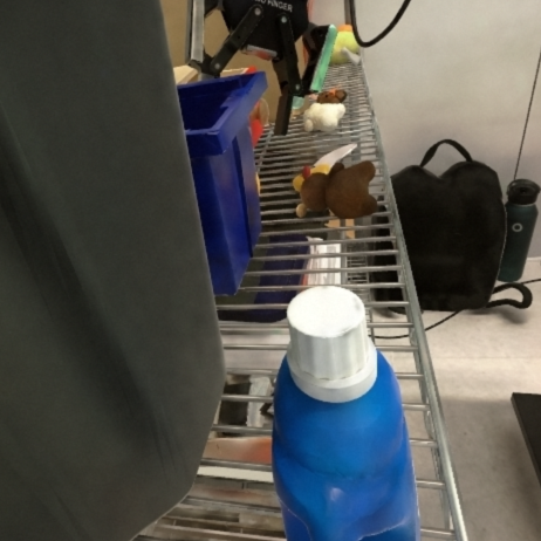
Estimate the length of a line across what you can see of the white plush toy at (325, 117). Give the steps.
Physical size ~ 5.3 cm
Endpoints: (303, 117), (341, 117)
Size in the image = 341 - 303 = 38 px
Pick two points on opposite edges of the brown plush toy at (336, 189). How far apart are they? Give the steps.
Physical size ~ 6.1 cm
Endpoints: (299, 191), (368, 189)
Size in the image = sqrt((368 - 299)**2 + (191 - 189)**2) = 69 px
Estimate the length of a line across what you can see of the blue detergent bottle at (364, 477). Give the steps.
Physical size ~ 4.0 cm
Endpoints: (274, 485), (414, 473)
Size in the image = sqrt((414 - 274)**2 + (485 - 473)**2) = 141 px
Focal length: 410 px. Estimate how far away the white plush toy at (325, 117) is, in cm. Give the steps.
Distance from the camera = focal length * physical size / size in the image = 410 * 5.3 / 38 = 57.2 cm
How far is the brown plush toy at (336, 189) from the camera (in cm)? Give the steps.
Distance from the camera = focal length * physical size / size in the image = 410 * 6.1 / 69 = 36.2 cm
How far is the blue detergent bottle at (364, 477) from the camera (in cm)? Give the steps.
Distance from the camera = focal length * physical size / size in the image = 410 * 4.0 / 141 = 11.6 cm
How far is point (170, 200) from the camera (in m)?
0.158
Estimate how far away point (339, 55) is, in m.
0.842
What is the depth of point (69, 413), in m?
0.124
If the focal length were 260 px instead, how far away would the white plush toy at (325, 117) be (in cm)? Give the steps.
Distance from the camera = focal length * physical size / size in the image = 260 * 5.3 / 38 = 36.3 cm
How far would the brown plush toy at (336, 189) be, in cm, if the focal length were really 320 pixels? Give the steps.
Distance from the camera = focal length * physical size / size in the image = 320 * 6.1 / 69 = 28.3 cm
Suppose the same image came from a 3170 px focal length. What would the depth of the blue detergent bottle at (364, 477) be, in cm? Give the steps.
Distance from the camera = focal length * physical size / size in the image = 3170 * 4.0 / 141 = 89.9 cm
